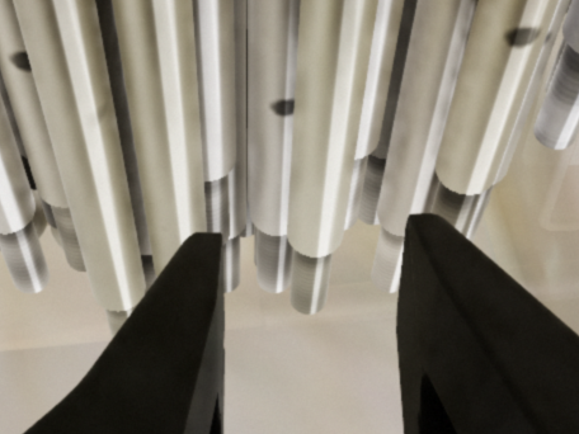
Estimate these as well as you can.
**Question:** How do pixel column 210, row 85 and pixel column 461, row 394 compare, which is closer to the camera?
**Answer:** pixel column 461, row 394

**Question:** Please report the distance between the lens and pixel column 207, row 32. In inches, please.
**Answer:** 4.7 inches

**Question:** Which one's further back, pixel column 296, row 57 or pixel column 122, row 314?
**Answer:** pixel column 122, row 314

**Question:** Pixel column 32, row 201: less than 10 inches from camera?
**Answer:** yes

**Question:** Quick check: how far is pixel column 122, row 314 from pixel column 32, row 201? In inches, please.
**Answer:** 0.9 inches

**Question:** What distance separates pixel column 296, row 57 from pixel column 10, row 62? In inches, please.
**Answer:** 1.3 inches

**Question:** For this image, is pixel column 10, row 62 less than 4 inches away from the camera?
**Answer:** no

